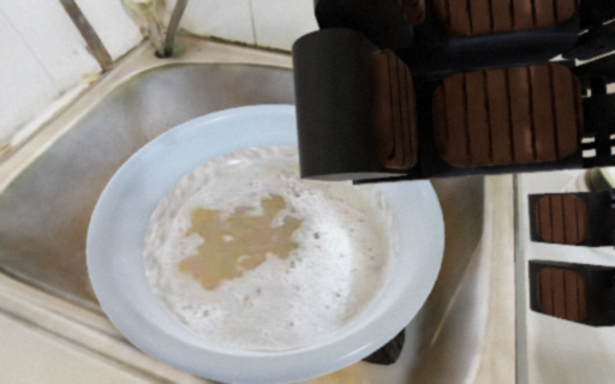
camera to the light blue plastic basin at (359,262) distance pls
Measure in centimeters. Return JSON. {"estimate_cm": 42.0}
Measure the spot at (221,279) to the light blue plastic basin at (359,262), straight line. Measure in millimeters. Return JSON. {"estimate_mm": 173}
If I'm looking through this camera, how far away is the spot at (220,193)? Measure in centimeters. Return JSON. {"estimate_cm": 49.5}
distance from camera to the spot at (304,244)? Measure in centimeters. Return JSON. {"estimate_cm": 43.5}
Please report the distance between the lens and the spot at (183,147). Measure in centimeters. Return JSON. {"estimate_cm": 47.1}
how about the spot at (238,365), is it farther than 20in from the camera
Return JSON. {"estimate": false}
